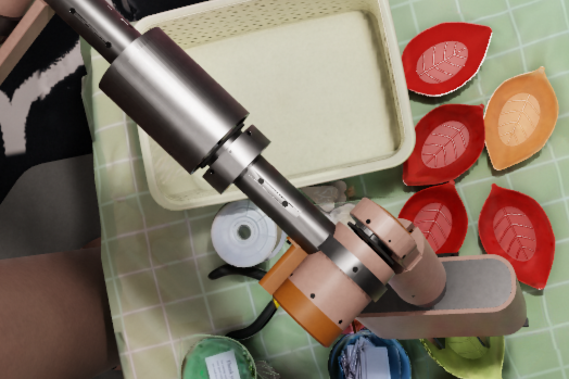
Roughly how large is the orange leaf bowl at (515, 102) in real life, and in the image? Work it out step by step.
True span ≈ 8.1 cm
Opposite edges: (504, 81), (533, 154)
Apparent span = √((533 − 504)² + (154 − 81)²) = 79 px
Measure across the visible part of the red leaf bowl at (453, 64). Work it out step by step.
True span ≈ 7.6 cm
Opposite edges: (446, 21), (446, 93)
Apparent span = 93 − 21 = 72 px
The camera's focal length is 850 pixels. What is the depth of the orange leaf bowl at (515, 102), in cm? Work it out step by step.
Distance from the camera = focal length × true span / apparent span = 850 × 8.1 / 79 = 87.2 cm
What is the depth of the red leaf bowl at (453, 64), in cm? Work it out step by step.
Distance from the camera = focal length × true span / apparent span = 850 × 7.6 / 72 = 89.7 cm
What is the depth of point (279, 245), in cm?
94.0
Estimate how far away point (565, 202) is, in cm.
89.9
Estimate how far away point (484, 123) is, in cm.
89.8
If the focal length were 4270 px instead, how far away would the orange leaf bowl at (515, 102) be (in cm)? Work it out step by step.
Distance from the camera = focal length × true span / apparent span = 4270 × 8.1 / 79 = 437.8 cm
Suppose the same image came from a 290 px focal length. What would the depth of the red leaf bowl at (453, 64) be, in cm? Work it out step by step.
Distance from the camera = focal length × true span / apparent span = 290 × 7.6 / 72 = 30.6 cm
